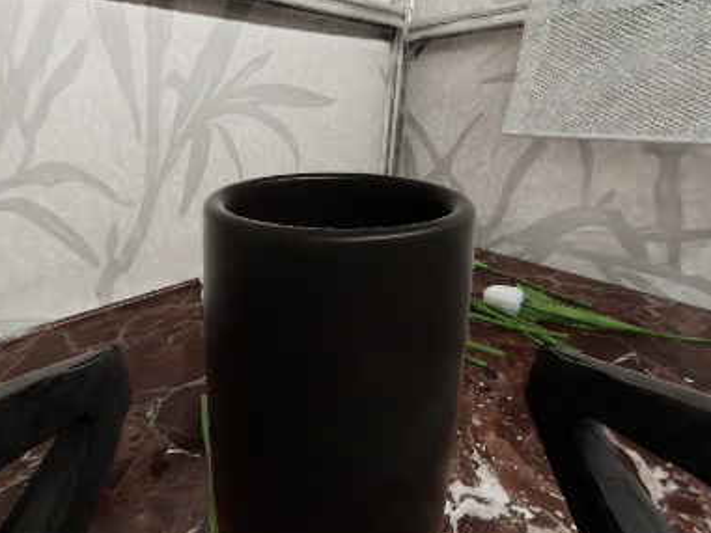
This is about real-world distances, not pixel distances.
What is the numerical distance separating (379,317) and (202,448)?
10.04 inches

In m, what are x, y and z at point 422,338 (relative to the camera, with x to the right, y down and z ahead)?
(0.013, 0.016, 0.078)

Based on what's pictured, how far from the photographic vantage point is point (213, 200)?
0.281 feet

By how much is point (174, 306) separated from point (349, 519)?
426 mm

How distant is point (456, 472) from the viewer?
26.0 cm

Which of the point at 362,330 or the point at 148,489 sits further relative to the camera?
the point at 148,489

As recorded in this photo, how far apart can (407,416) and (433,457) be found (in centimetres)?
2.2

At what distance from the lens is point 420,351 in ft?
0.259

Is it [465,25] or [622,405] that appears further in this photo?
[465,25]

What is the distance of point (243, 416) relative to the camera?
0.083 meters

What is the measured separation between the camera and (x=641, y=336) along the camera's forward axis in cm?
45.4

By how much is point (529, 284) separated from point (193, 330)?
467 mm

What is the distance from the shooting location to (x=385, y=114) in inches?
31.35

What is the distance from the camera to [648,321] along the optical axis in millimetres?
488

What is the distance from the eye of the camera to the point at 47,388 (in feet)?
0.162

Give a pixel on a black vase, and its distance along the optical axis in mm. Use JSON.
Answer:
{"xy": [292, 407], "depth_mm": 76}

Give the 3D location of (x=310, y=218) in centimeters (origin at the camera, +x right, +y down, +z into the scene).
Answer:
(-1.8, -1.6, 13.0)

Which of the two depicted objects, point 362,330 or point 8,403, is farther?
point 362,330
